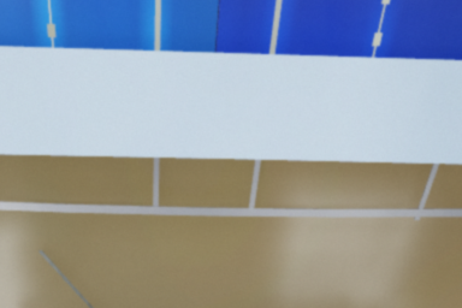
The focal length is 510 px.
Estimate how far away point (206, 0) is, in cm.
8.4
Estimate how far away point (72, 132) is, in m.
0.095
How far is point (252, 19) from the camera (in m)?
0.086
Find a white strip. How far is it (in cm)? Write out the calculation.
Position in the image: (255, 116)
Endpoints: (188, 157), (191, 51)
Span in the image = sqrt((191 - 188)^2 + (157 - 51)^2) = 106 px
Real span: about 2.0 cm
Depth = focal length * real span / span in the image = 510 * 2.0 / 106 = 9.6 cm
